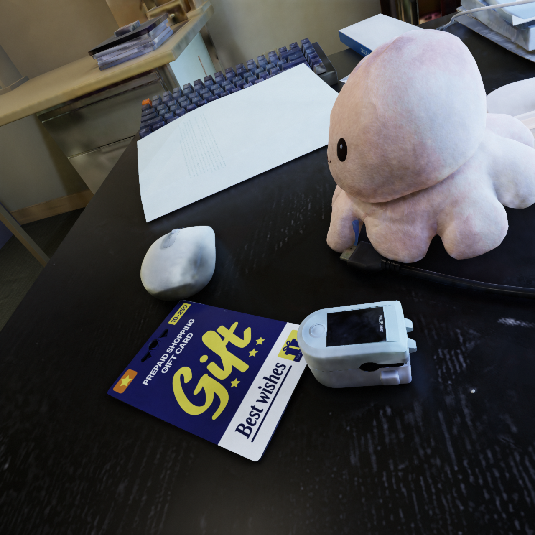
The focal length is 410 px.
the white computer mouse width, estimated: 6.3cm.
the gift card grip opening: 9.2cm.
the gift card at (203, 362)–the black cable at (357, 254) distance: 13.5cm.
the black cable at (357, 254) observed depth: 30.1cm.
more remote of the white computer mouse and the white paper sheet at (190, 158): The white paper sheet.
